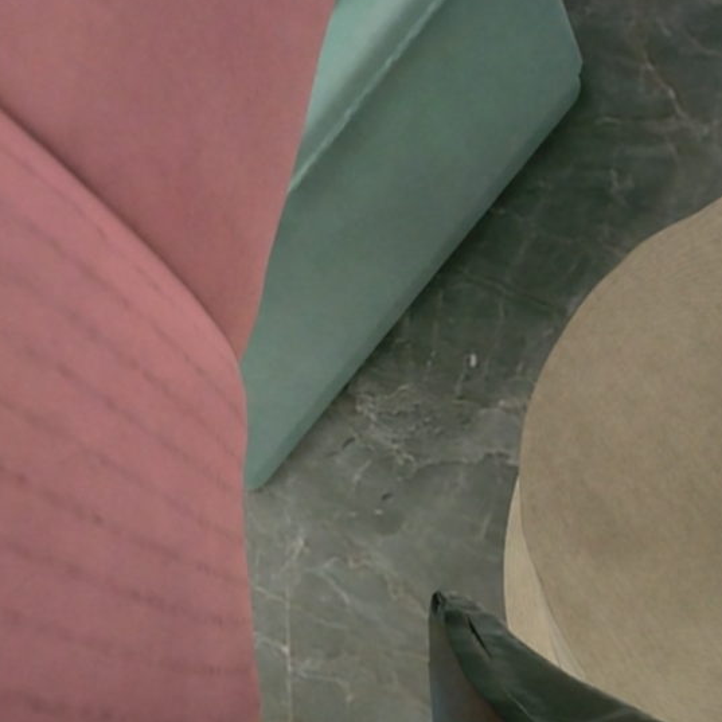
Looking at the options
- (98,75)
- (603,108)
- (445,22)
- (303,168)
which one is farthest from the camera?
(603,108)

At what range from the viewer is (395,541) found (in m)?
0.431

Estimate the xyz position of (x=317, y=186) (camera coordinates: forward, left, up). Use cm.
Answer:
(36.4, 1.5, 6.2)

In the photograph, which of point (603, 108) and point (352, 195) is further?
point (603, 108)

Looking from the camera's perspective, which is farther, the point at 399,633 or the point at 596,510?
the point at 399,633

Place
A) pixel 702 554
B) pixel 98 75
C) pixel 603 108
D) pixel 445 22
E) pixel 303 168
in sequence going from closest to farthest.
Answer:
pixel 98 75, pixel 702 554, pixel 303 168, pixel 445 22, pixel 603 108

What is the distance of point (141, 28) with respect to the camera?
90 millimetres

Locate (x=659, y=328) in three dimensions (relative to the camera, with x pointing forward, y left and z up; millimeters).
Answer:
(231, -66, 7)

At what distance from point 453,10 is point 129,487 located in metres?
0.310

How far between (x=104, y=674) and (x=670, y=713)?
0.532 feet

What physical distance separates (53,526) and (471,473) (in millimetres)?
360

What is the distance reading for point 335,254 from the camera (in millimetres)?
396

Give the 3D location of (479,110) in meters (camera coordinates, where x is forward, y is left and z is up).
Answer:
(0.405, -0.047, 0.098)

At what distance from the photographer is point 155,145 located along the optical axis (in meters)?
0.093

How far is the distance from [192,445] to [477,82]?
323mm

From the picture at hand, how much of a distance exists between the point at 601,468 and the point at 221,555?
0.141 metres

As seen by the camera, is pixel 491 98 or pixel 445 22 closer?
pixel 445 22

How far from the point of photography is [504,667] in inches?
3.88

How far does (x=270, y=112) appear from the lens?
0.117 meters

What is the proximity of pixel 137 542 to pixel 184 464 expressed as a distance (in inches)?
0.51

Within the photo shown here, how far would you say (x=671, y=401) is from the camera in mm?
224

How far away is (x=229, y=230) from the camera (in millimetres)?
110

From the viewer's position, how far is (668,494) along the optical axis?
0.715ft
